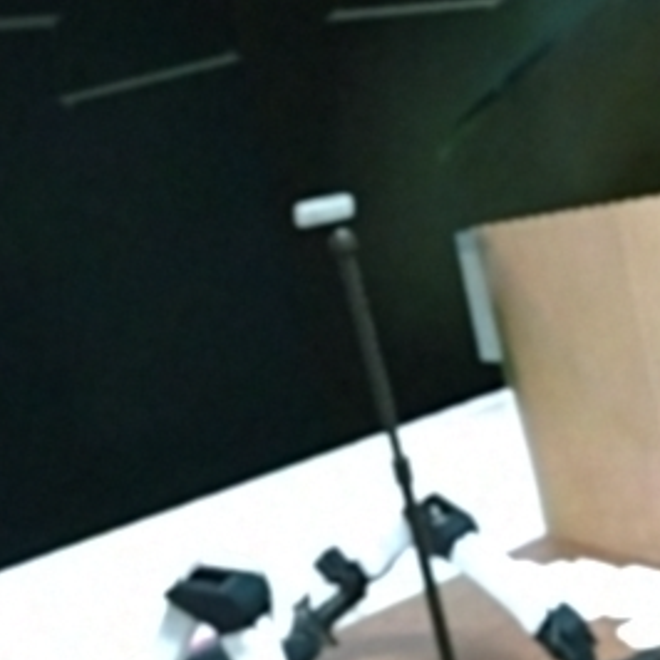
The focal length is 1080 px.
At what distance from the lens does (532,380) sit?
101.22 inches

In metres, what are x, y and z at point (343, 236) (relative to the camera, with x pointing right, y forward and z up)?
(0.023, 1.527, 0.128)

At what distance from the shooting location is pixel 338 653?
2.272 metres

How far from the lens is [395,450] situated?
157.3cm

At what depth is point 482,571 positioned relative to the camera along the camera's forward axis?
1.836 m

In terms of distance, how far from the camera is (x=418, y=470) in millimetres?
2539

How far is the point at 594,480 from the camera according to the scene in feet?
8.034

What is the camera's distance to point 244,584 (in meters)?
1.520

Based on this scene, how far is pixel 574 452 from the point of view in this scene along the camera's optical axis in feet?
8.175

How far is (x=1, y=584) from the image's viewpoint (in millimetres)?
2123
